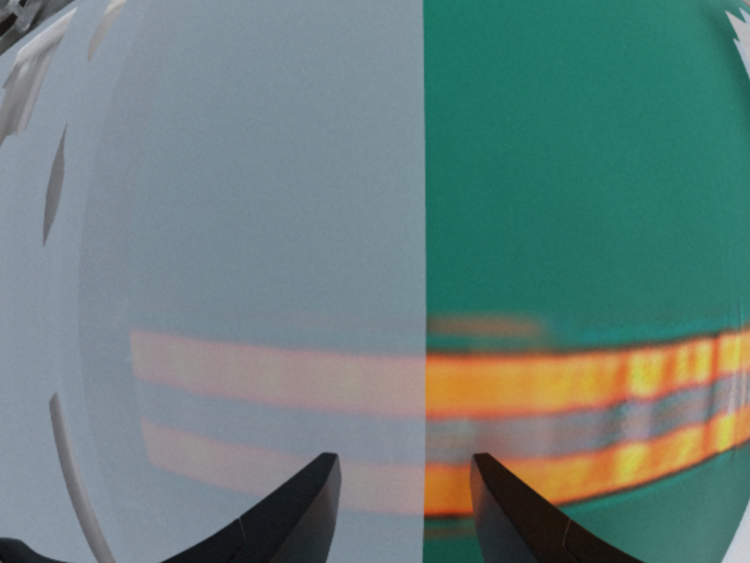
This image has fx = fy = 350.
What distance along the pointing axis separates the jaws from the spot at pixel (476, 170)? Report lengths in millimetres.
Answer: 27mm
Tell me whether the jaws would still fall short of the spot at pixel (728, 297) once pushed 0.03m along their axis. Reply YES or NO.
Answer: NO
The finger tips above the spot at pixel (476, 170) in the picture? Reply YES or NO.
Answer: NO
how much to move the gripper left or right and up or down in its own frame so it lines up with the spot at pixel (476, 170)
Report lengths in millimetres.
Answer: 21mm right and 79mm up
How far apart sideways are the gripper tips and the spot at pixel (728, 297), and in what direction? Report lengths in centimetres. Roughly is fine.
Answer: 13cm right
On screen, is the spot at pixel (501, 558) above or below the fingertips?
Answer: below
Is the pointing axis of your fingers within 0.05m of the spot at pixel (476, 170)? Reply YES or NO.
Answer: NO
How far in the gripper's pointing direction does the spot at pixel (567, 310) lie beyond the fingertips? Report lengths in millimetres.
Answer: 19mm
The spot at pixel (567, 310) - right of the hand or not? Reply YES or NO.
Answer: YES
